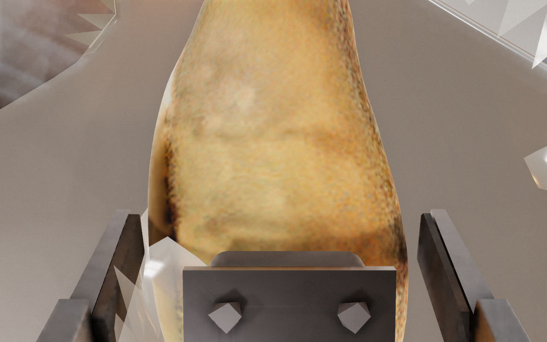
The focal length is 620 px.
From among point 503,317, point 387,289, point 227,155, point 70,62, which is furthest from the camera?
point 70,62

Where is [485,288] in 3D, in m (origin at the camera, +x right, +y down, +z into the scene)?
(0.050, 0.028, 0.147)

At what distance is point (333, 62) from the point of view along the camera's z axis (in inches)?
6.59

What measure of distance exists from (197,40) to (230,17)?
1.1 centimetres

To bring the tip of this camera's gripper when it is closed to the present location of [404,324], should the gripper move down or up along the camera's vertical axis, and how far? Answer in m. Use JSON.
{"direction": "down", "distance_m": 0.025}

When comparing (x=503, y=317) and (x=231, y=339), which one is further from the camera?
(x=503, y=317)

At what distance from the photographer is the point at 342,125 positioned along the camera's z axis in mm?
165

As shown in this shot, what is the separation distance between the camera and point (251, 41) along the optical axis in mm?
164

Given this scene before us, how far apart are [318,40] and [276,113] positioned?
0.93 inches

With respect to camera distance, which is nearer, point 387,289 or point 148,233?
point 387,289

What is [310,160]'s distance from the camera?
0.16 metres

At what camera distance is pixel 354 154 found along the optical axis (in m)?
0.17

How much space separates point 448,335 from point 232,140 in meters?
0.07

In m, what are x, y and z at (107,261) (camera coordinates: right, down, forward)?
(-0.042, 0.023, 0.156)

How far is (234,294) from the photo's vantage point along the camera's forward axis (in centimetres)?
7.8

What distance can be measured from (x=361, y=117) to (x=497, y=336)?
0.224 feet

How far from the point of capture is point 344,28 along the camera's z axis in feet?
0.56

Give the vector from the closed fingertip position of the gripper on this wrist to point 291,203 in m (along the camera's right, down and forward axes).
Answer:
(0.003, -0.010, -0.021)

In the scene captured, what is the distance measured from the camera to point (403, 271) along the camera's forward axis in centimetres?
17.1

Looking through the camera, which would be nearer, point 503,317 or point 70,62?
point 503,317

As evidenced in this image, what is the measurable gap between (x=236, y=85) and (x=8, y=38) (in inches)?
3.28

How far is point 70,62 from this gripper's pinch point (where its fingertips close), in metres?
0.09

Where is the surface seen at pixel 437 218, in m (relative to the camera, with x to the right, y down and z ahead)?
(0.046, 0.013, 0.173)

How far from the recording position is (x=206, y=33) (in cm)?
16.9

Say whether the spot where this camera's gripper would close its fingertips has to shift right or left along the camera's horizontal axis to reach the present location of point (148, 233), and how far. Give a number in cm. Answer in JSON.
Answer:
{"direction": "left", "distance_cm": 3.7}

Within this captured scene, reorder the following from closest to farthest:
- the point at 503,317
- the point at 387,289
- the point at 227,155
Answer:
the point at 387,289
the point at 503,317
the point at 227,155

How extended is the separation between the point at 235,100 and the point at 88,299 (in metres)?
0.06
